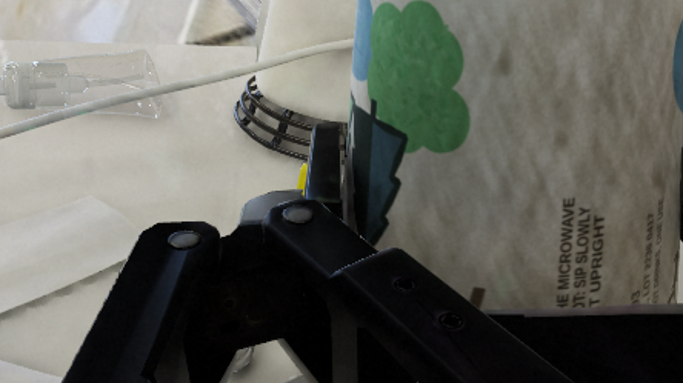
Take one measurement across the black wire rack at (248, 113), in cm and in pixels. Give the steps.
Actual size ≈ 4.4 cm
Opposite edges: (258, 142), (287, 109)
Apparent size = √((287 − 258)² + (142 − 109)²) = 44 px
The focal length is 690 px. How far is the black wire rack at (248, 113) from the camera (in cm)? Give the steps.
Distance = focal length × actual size ÷ apparent size = 690 × 4.4 ÷ 44 = 69.0 cm
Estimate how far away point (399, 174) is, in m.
0.13
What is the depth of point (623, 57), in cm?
11.1
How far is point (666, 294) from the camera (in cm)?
13.8
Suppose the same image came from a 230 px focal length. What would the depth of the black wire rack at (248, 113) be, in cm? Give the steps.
Distance = focal length × actual size ÷ apparent size = 230 × 4.4 ÷ 44 = 23.0 cm
